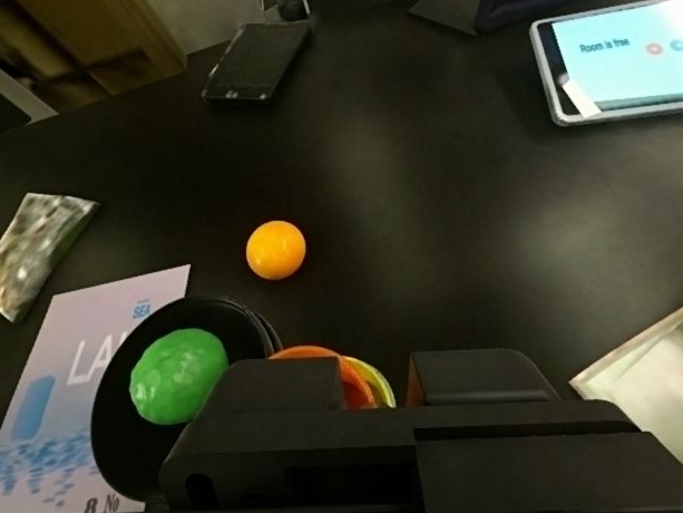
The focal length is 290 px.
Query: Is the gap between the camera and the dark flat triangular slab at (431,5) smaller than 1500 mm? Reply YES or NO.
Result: YES
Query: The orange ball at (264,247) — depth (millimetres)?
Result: 360
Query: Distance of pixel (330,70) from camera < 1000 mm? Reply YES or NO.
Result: YES
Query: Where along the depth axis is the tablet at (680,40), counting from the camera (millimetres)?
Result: 346
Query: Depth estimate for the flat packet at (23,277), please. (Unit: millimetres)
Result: 489
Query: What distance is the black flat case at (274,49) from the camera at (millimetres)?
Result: 623
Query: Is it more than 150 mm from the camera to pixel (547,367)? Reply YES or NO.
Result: YES
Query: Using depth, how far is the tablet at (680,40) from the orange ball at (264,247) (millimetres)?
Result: 649
